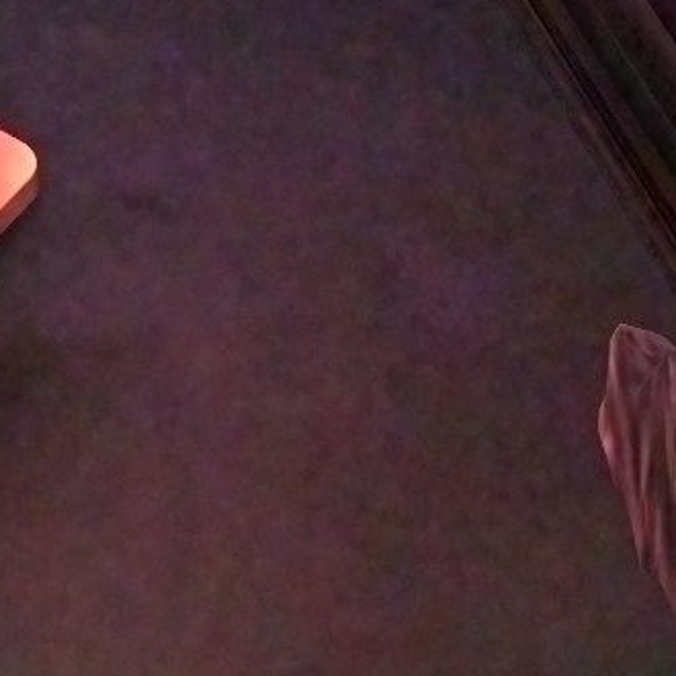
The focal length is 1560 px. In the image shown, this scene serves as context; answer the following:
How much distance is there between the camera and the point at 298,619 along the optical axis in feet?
0.97

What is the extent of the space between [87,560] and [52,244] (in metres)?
0.07

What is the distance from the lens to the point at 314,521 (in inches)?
12.03

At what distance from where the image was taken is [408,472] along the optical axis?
313 millimetres

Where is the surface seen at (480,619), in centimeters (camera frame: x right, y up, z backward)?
(2.6, -5.3, -29.8)

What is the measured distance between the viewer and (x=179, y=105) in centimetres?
36.0

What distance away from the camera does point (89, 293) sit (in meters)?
0.33

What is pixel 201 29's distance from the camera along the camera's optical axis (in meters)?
0.37

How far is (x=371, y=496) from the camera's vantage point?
0.31 meters

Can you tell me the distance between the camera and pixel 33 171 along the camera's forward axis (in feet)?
1.10

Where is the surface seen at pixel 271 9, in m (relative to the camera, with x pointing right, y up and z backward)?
(-0.016, 0.081, -0.379)

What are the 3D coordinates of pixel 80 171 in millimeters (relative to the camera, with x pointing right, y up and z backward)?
(-58, 38, -347)

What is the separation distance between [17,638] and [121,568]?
0.02 m

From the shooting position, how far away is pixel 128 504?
0.997 feet
